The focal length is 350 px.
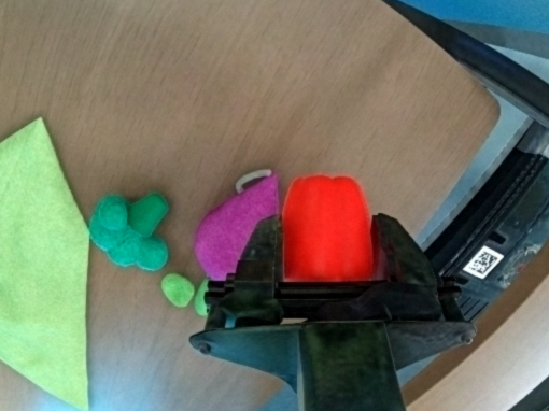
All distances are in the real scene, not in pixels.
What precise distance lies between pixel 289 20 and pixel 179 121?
0.283 feet

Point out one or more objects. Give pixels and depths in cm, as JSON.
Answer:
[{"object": "yellow green cloth", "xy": [30, 267], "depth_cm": 21.6}, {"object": "green broccoli toy", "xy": [113, 228], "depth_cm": 19.3}]

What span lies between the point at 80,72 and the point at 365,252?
184 millimetres

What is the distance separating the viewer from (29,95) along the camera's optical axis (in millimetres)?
176

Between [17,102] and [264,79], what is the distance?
0.159 metres

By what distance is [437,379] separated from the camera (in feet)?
0.685

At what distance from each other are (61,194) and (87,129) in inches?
1.90

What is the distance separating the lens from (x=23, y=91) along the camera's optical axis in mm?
174

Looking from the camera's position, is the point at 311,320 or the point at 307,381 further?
the point at 311,320

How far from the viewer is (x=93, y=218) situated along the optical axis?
0.640 feet

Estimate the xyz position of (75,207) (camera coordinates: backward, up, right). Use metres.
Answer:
(-0.216, -0.002, -0.136)

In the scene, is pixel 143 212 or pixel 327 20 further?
pixel 143 212

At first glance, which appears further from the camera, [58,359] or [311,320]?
[58,359]

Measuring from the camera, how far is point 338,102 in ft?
0.680

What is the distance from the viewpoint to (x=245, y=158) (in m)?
0.219

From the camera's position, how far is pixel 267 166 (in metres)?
0.223

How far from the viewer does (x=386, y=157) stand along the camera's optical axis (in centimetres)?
23.1

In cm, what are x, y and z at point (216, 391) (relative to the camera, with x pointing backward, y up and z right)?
(-35.0, -20.5, -6.5)
